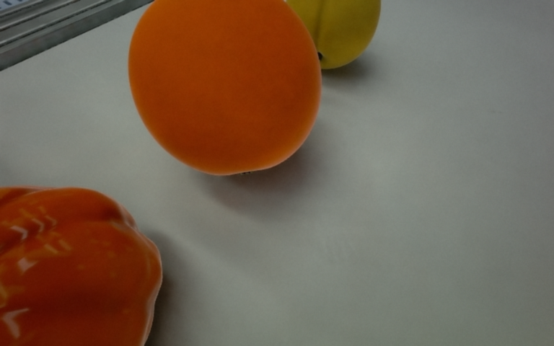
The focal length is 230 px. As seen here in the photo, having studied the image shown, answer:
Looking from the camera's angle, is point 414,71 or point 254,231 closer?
point 254,231

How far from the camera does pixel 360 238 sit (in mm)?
102

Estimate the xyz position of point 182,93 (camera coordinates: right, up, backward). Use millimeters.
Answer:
(-27, 23, -65)

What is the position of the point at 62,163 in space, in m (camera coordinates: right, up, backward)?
(-0.121, 0.005, -0.128)

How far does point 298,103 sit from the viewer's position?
7.6cm

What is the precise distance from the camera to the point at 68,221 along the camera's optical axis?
61mm

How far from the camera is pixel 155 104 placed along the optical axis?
7.0 centimetres

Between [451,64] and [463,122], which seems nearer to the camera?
[463,122]

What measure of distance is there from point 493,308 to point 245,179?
0.379ft

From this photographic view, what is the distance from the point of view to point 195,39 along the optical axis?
0.201 feet

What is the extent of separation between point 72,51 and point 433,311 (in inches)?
11.68

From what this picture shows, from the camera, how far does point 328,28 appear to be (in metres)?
0.128

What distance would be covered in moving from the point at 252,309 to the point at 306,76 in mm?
88

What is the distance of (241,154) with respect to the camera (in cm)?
7.8

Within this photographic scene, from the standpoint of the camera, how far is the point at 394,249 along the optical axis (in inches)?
3.92

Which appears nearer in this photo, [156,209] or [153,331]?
[153,331]

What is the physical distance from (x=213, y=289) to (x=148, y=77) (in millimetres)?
80
